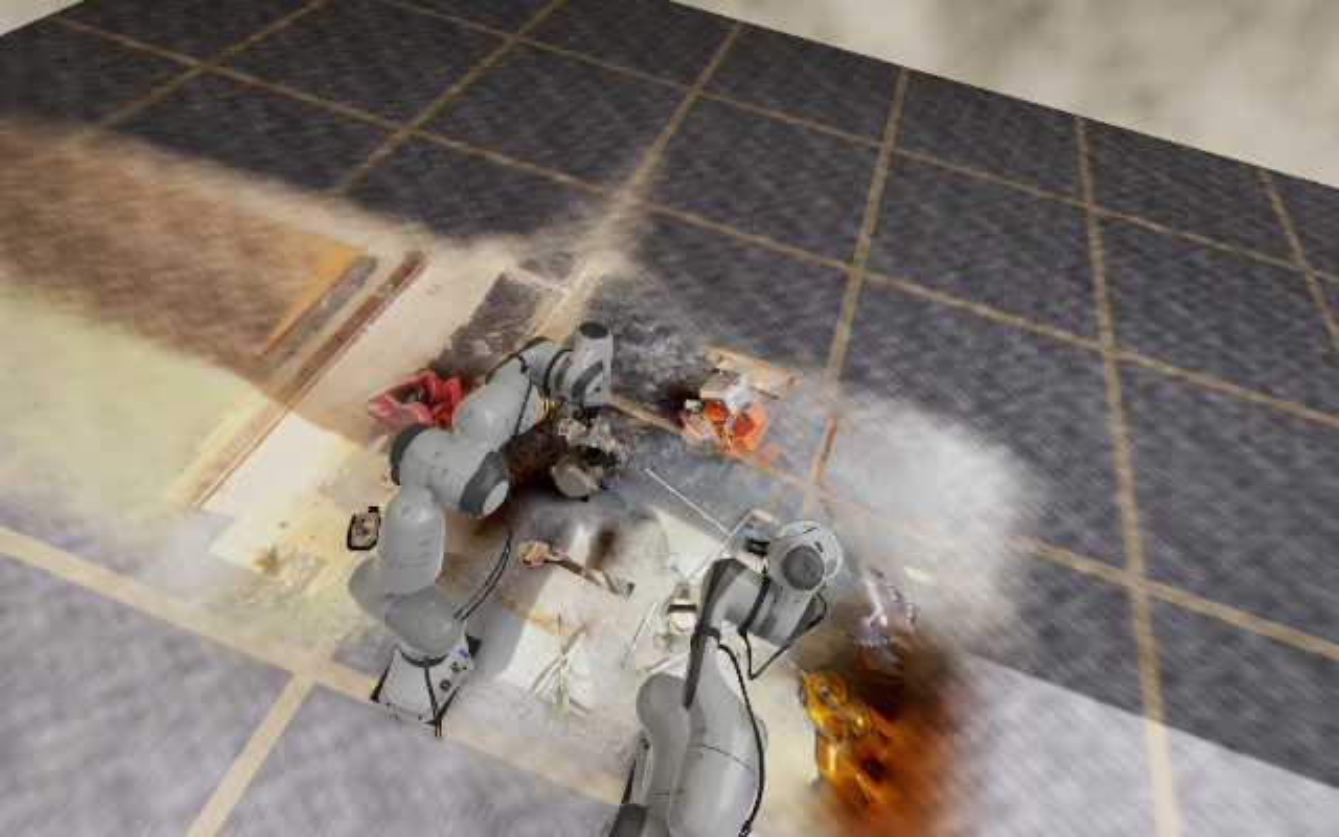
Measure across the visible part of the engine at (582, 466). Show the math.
True size ≈ 21.9 cm
Edges: (550, 473), (629, 458)
Size in pixels = √((629 - 550)² + (473 - 458)²) = 80 px
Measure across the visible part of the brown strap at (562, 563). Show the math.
True size ≈ 32.5 cm
Edges: (517, 549), (633, 585)
Size in pixels = √((633 - 517)² + (585 - 549)²) = 121 px
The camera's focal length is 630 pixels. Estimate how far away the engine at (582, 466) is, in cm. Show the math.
Distance = focal length × true size / size in pixels = 630 × 21.9 / 80 = 172.5 cm
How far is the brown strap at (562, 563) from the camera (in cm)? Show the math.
Distance = focal length × true size / size in pixels = 630 × 32.5 / 121 = 169.2 cm
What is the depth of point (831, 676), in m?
1.565
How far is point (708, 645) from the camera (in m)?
0.964
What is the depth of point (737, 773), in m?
0.837
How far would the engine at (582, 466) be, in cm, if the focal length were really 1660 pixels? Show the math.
Distance = focal length × true size / size in pixels = 1660 × 21.9 / 80 = 454.4 cm
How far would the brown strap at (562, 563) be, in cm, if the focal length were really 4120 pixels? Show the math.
Distance = focal length × true size / size in pixels = 4120 × 32.5 / 121 = 1106.6 cm
